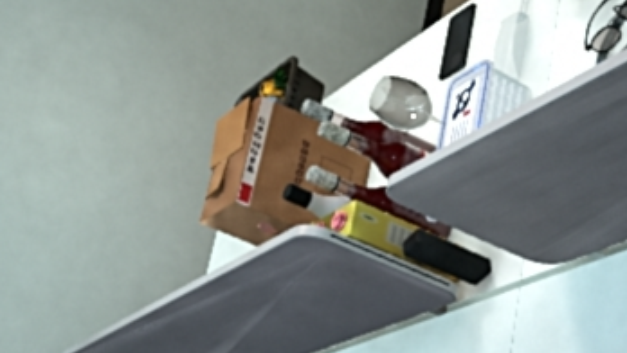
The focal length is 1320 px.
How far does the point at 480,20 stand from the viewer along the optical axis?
8.916 feet

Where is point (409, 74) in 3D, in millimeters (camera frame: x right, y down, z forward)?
(210, -223, 2911)

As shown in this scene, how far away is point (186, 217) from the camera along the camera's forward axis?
3932mm

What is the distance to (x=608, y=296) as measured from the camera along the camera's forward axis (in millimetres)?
2010

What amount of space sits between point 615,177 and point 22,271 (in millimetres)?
2195

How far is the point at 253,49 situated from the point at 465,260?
6.802 ft

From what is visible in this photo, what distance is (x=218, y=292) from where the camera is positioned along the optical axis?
252.6 cm

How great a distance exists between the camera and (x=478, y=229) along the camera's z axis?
6.705 feet

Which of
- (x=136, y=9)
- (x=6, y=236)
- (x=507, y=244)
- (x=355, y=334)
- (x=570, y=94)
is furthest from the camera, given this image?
(x=136, y=9)

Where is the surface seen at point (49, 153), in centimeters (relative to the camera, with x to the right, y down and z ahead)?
(-76.2, -6.5, 376.8)

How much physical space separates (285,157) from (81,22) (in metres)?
1.385

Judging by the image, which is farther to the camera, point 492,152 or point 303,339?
point 303,339

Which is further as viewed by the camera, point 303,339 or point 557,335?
point 303,339

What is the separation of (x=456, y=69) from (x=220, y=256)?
1057 mm

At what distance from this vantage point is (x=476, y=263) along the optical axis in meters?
2.297

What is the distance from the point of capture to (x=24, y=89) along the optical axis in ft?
12.427

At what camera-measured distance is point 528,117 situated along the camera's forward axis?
67.49 inches

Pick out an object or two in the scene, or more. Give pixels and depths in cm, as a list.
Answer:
- wine glass (415, 112): 245.9 cm
- black rectangular block (465, 260): 228.8 cm
